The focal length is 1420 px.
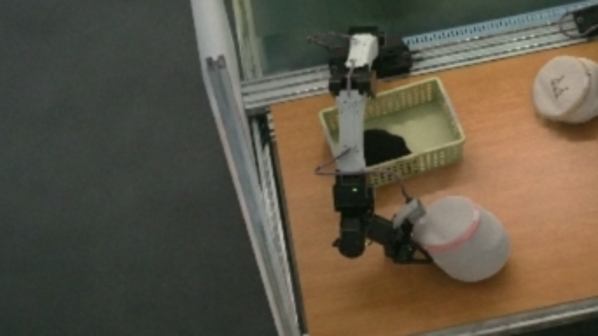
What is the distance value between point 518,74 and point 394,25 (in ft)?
1.158

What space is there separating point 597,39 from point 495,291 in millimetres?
759

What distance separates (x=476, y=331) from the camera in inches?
117.17

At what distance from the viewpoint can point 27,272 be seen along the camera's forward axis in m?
4.170

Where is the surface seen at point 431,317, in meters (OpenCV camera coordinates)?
(0.281, 0.319, 3.002)

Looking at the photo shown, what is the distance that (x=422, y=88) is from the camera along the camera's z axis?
3.313m

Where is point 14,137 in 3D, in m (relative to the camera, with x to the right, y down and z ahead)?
(-0.884, -0.095, 4.492)

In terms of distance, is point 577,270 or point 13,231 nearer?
point 577,270

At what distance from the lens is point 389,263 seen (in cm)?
310.1

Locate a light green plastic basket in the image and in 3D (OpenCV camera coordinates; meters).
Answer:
[438,128], at (0.325, -0.092, 3.307)

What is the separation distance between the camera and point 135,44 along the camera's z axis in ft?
15.304

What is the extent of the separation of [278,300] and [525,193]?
710 millimetres

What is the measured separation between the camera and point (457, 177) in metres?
3.216

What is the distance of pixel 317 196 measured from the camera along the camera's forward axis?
3.238m

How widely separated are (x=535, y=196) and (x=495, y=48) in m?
0.457

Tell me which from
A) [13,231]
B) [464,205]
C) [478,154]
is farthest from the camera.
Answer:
[13,231]

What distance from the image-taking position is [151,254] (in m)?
4.146

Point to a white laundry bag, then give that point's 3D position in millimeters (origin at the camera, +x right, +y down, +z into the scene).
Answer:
[555,88], at (592, -185, 3252)

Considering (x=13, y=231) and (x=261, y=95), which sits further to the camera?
(x=13, y=231)
